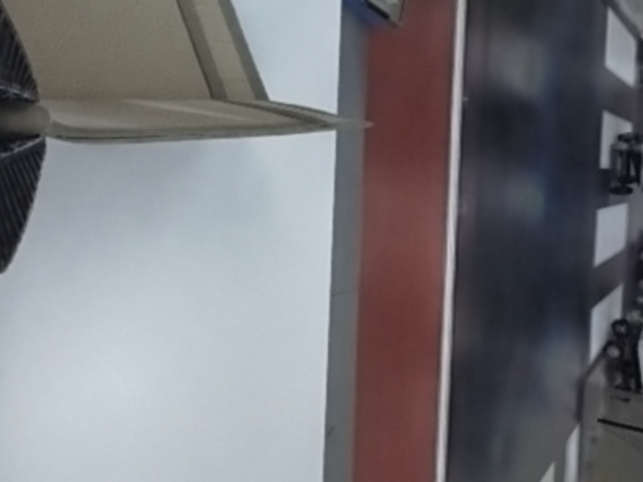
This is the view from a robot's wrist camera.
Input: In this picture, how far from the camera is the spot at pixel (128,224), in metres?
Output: Roughly 0.401 meters.
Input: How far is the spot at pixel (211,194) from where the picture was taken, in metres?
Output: The depth is 0.463 meters.
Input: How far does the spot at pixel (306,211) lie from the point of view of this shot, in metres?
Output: 0.568 meters.
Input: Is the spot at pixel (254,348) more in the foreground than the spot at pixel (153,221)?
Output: No
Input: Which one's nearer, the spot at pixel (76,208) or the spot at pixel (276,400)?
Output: The nearer one is the spot at pixel (76,208).
